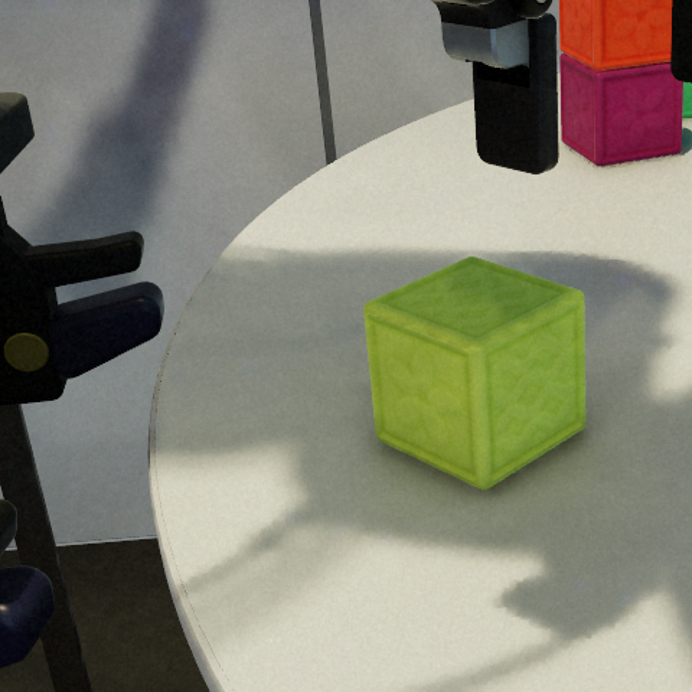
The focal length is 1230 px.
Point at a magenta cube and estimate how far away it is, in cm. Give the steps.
Position in the image: (603, 116)
Endpoints: (561, 110), (682, 110)
Apparent span = 682 - 561 = 121 px
True span ~ 7.3 cm
Depth = focal length * true span / apparent span = 1230 * 7.3 / 121 = 74.2 cm
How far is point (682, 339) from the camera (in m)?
0.497
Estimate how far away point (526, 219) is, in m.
0.626
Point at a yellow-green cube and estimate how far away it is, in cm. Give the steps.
Position in the image: (440, 340)
Endpoints: (369, 373), (584, 373)
Apparent span = 584 - 369 = 215 px
True span ~ 7.4 cm
Depth = focal length * true span / apparent span = 1230 * 7.4 / 215 = 42.3 cm
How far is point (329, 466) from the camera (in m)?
0.422
